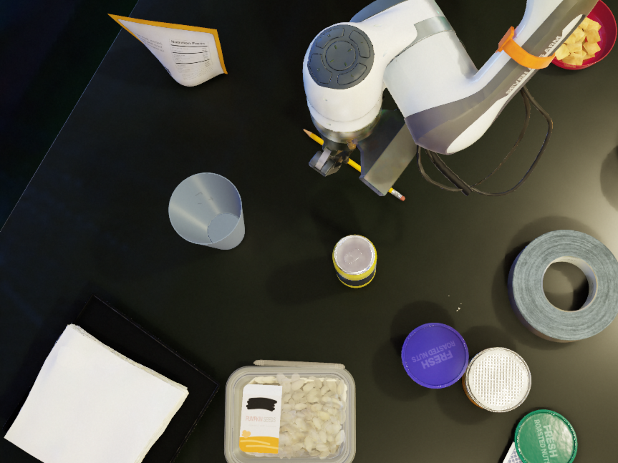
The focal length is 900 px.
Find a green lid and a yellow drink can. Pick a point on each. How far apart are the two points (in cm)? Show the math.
Green lid: at (546, 446), depth ~ 124.2 cm
Yellow drink can: at (360, 250), depth ~ 116.9 cm
Difference in the image plane ~ 37.5 cm
Depth difference = 124.2 - 116.9 = 7.3 cm
Distance = sqrt(difference in the image plane**2 + depth difference**2) = sqrt(37.5**2 + 7.3**2) = 38.2 cm
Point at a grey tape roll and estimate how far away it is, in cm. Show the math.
Pixel: (561, 323)
Edges: (525, 327), (606, 246)
Apparent size = sqrt((606 - 525)**2 + (327 - 246)**2) = 115 px
Physical size ~ 16.0 cm
Distance = focal length * physical size / apparent size = 900 * 16.0 / 115 = 125.2 cm
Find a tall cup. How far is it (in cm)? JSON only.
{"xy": [215, 219], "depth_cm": 132.0}
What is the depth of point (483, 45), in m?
1.38
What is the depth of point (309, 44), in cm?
138.1
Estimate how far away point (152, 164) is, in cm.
134.0
